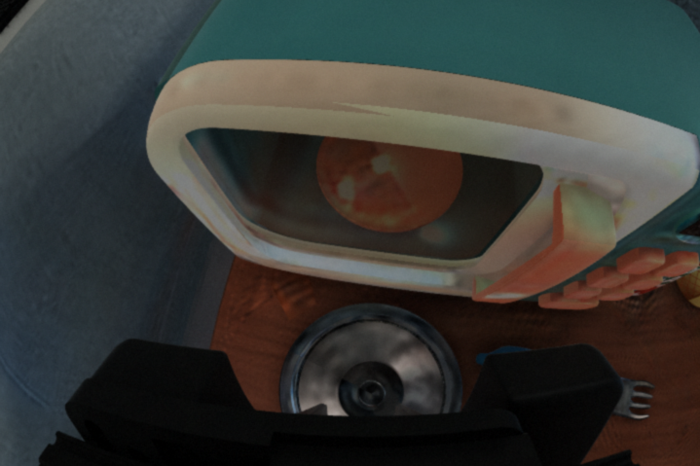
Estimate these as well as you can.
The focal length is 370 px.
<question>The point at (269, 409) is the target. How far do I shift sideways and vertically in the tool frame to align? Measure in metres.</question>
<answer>0.051 m to the left and 0.031 m down</answer>
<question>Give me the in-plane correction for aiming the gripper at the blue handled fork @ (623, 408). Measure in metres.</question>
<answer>0.164 m to the right and 0.045 m down</answer>
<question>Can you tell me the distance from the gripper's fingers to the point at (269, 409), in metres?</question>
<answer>Roughly 0.065 m</answer>
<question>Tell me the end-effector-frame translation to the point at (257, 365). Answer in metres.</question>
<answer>0.059 m to the left, 0.013 m down and 0.042 m forward</answer>
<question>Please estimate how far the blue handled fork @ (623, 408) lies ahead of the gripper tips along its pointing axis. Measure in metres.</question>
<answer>Roughly 0.011 m</answer>
